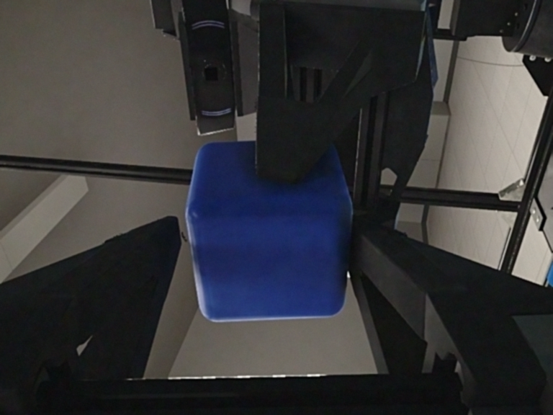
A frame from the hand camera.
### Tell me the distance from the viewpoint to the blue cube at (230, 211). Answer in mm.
128 mm

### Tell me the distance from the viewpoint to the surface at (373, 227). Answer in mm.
141 mm

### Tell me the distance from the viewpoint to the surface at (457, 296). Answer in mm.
89 mm

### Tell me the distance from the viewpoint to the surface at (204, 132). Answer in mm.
310 mm

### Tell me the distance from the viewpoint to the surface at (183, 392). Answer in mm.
84 mm

